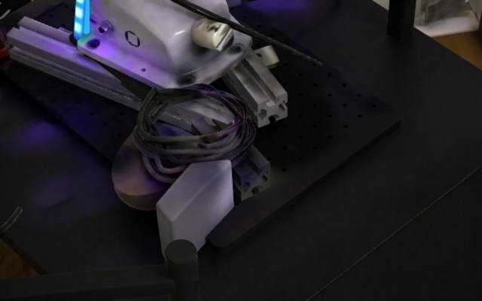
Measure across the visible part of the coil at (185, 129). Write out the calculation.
True span ≈ 13.5 cm
Opposite edges: (134, 143), (249, 112)
Span in pixels = √((249 − 134)² + (143 − 112)²) = 119 px
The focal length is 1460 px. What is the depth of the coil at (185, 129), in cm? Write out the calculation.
Depth = focal length × true span ÷ span in pixels = 1460 × 13.5 ÷ 119 = 165.6 cm
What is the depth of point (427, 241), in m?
1.520
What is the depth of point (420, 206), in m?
1.674
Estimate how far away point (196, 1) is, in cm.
171.1
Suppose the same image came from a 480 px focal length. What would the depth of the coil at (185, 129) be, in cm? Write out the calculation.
Depth = focal length × true span ÷ span in pixels = 480 × 13.5 ÷ 119 = 54.5 cm
